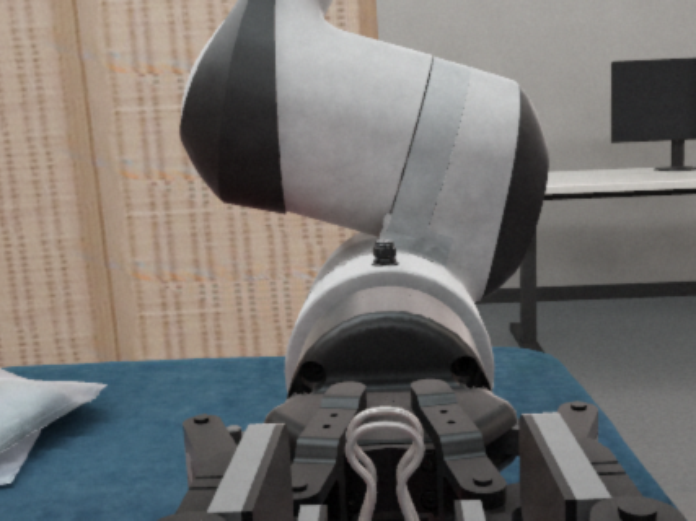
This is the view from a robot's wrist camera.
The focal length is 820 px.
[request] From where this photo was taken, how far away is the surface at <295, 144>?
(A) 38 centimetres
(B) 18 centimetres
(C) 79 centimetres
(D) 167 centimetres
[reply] (A) 38 centimetres
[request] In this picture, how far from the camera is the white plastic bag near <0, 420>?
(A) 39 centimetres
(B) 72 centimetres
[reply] (B) 72 centimetres
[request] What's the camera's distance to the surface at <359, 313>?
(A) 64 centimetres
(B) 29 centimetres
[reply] (B) 29 centimetres
